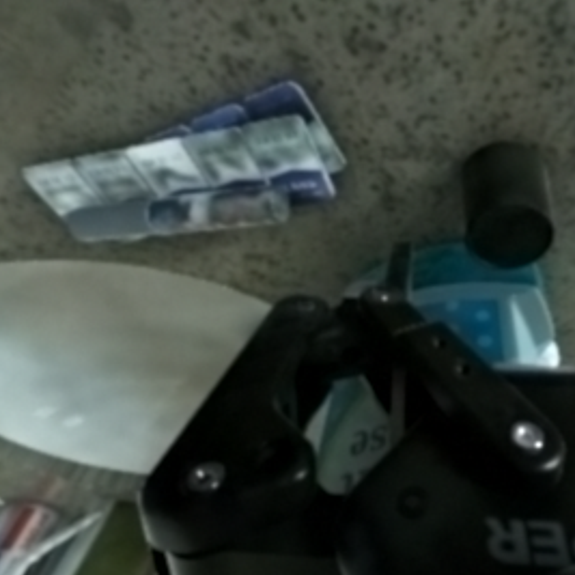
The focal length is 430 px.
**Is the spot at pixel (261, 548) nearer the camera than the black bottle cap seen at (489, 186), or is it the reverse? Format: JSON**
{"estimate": "spot at pixel (261, 548)"}

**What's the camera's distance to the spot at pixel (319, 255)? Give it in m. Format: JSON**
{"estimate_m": 0.264}

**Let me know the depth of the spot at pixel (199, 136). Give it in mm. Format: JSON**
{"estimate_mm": 212}

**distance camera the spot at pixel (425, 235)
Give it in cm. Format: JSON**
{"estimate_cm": 22.9}

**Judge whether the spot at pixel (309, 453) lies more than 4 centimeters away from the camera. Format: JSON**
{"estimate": true}

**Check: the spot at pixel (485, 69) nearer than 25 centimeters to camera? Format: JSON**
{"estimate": true}

